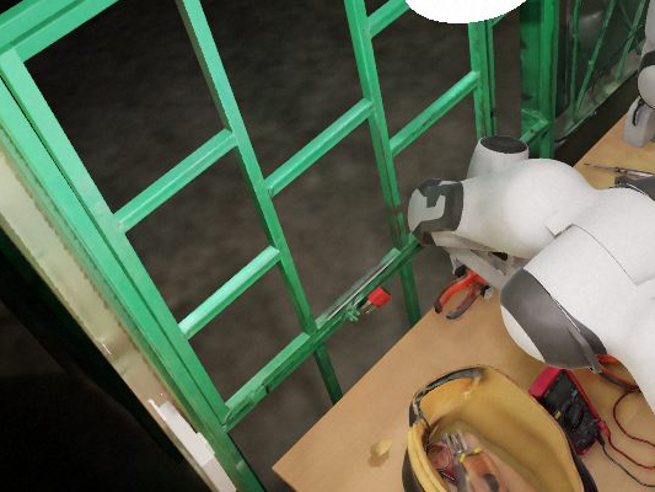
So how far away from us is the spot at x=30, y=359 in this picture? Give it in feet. 8.5 feet.
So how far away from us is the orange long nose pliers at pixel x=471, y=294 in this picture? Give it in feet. 4.3 feet.
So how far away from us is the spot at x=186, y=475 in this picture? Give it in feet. 7.2 feet.
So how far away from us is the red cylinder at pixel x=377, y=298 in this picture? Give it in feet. 4.3 feet.
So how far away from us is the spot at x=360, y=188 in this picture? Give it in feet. 9.1 feet.
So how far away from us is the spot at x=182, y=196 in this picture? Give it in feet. 9.6 feet.
